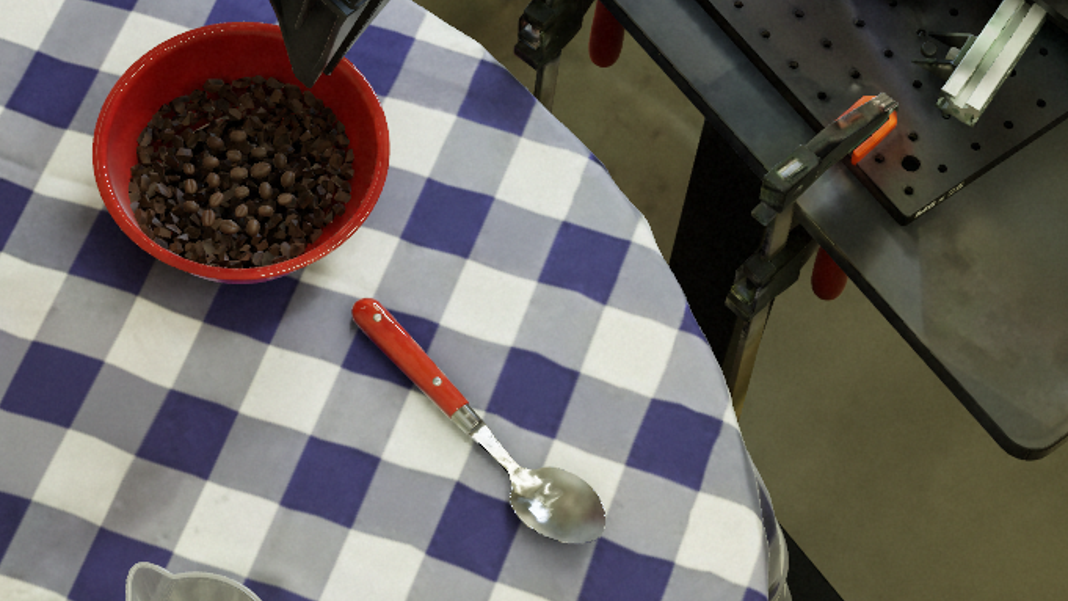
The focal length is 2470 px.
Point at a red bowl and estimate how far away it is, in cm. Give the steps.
Pixel: (130, 98)
Edges: (110, 91), (369, 214)
Size in pixels = √((369 - 110)² + (214 - 91)²) = 287 px
Physical size ≈ 16.3 cm
Depth = focal length · physical size / size in pixels = 2470 · 16.3 / 287 = 140.3 cm
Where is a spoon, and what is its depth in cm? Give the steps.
Pixel: (552, 517)
Edges: (381, 351), (597, 539)
Size in pixels = √((597 - 381)² + (539 - 351)²) = 286 px
Physical size ≈ 16.3 cm
Depth = focal length · physical size / size in pixels = 2470 · 16.3 / 286 = 140.8 cm
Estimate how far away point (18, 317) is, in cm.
136.0
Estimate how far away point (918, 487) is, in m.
2.15
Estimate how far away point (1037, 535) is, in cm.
213.0
